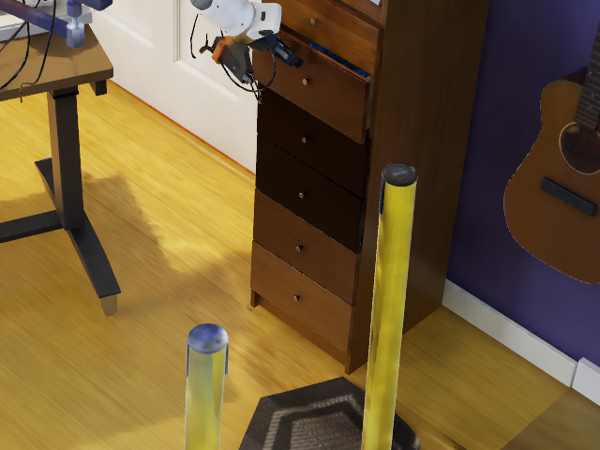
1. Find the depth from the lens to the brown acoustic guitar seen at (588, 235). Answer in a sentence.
The brown acoustic guitar seen at (588, 235) sits about 3.47 metres away.
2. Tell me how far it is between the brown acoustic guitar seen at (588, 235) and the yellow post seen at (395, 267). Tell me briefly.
Estimated: 0.58 metres.
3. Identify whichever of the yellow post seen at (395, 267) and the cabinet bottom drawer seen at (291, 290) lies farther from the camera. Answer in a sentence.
The cabinet bottom drawer, it's more distant.
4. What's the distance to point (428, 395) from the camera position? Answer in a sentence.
It's 3.94 metres away.
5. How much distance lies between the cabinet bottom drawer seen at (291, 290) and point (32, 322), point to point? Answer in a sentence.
It comes to 0.72 metres.
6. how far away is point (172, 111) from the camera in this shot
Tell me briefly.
Approximately 4.74 metres.
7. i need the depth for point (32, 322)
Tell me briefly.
Roughly 4.08 metres.
